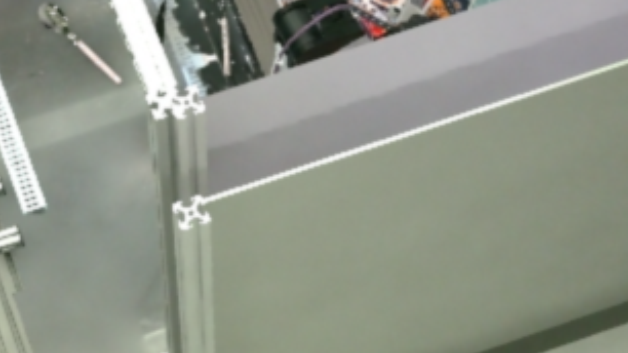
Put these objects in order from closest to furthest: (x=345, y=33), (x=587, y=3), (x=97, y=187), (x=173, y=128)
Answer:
(x=173, y=128) < (x=587, y=3) < (x=345, y=33) < (x=97, y=187)

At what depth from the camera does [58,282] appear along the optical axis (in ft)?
12.676

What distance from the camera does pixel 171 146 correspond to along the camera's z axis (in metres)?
3.019

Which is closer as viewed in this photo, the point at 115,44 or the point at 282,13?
the point at 282,13

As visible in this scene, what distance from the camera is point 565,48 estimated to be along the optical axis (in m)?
3.281

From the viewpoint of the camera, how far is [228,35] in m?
4.084

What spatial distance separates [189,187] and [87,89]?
3.202ft

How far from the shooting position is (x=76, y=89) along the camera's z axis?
402.6 centimetres

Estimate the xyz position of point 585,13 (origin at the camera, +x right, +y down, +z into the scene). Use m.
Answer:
(0.389, -0.234, 3.202)

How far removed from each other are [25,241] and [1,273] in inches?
2.88

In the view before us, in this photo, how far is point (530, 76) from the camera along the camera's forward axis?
3.324 metres

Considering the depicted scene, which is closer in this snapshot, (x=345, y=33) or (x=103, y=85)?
(x=345, y=33)

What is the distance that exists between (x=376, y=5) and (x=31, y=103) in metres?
0.647

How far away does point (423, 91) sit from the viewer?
10.585ft

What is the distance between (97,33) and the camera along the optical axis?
160.48 inches

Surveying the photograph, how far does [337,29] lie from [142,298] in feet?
1.992

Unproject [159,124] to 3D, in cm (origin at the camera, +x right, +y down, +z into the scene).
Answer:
(-20.3, -6.9, 292.1)
